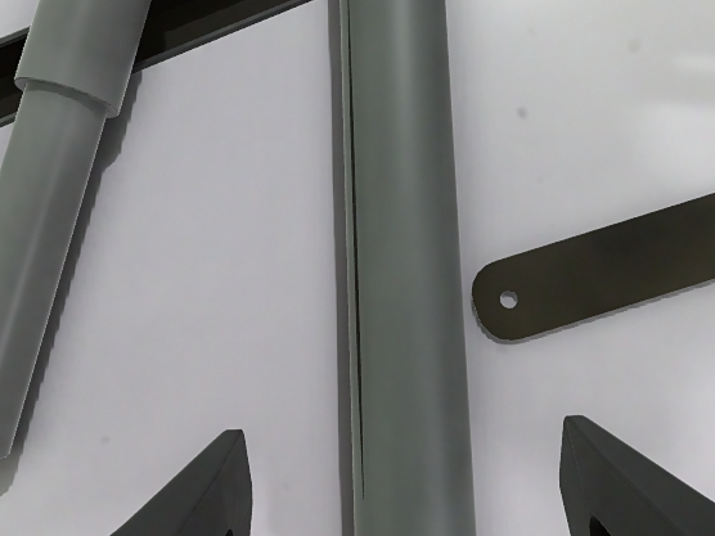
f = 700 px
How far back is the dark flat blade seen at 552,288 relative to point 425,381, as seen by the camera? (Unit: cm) roughly 2.7 cm
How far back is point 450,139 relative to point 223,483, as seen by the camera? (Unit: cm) roughly 7.5 cm
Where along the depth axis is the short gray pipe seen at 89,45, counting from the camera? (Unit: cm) roughly 17.2 cm
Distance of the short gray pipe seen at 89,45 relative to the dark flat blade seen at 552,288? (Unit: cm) roughly 13.2 cm
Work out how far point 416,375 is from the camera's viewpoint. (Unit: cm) roughly 15.4 cm
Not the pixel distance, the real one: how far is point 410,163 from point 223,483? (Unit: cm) roughly 9.0 cm
